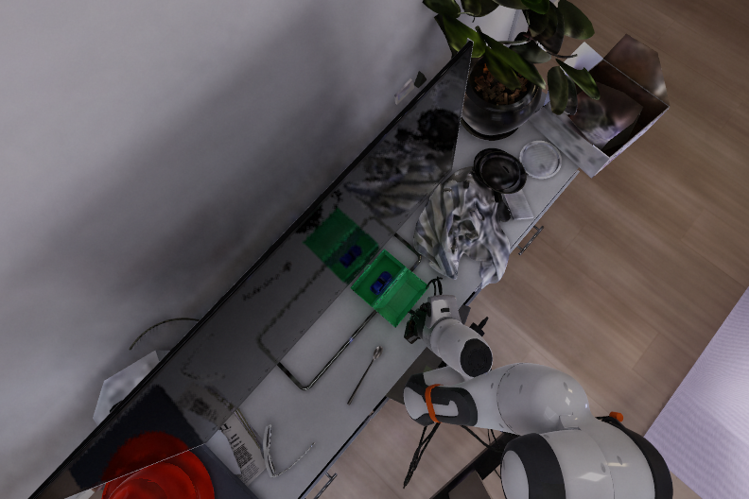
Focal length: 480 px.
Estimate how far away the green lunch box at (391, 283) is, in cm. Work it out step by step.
Actual size ≈ 13.4 cm
Endpoints: (372, 307), (405, 267)
Size in pixels = sqrt((405 - 372)^2 + (307 - 267)^2) = 52 px
Depth = focal length * actual size / size in pixels = 480 * 13.4 / 52 = 123.7 cm
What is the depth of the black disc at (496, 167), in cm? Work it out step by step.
Actual size ≈ 15.7 cm
Endpoints: (484, 149), (515, 192)
Size in pixels = sqrt((515 - 484)^2 + (192 - 149)^2) = 53 px
Depth = focal length * actual size / size in pixels = 480 * 15.7 / 53 = 142.2 cm
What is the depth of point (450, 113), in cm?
97.5
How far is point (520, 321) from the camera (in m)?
1.822
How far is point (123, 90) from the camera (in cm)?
69.5
